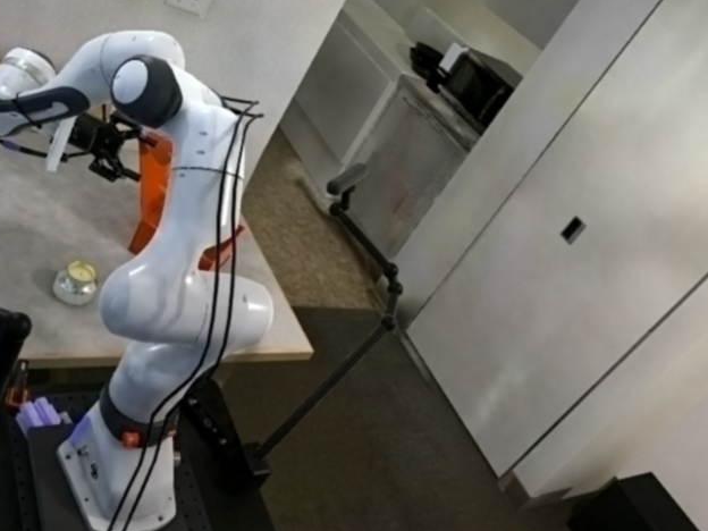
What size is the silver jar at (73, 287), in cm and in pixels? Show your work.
Real size ≈ 9.1 cm
Edge pixels: (66, 303), (86, 263)
Size in pixels = √((86 − 66)² + (303 − 263)²) = 45 px
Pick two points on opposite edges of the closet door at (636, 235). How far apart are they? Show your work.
Real size ≈ 78.0 cm
Edge pixels: (539, 159), (697, 282)
Size in pixels = √((697 − 539)² + (282 − 159)²) = 200 px
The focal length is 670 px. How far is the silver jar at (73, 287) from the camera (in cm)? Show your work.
Distance = focal length × real size ÷ size in pixels = 670 × 9.1 ÷ 45 = 135.5 cm
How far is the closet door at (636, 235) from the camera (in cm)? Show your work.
Distance = focal length × real size ÷ size in pixels = 670 × 78.0 ÷ 200 = 261.3 cm
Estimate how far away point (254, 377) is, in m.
2.542
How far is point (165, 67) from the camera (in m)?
0.987
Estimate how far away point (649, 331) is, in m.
2.351
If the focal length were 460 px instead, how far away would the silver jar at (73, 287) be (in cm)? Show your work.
Distance = focal length × real size ÷ size in pixels = 460 × 9.1 ÷ 45 = 93.0 cm
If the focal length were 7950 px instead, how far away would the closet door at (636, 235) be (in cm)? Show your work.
Distance = focal length × real size ÷ size in pixels = 7950 × 78.0 ÷ 200 = 3100.5 cm
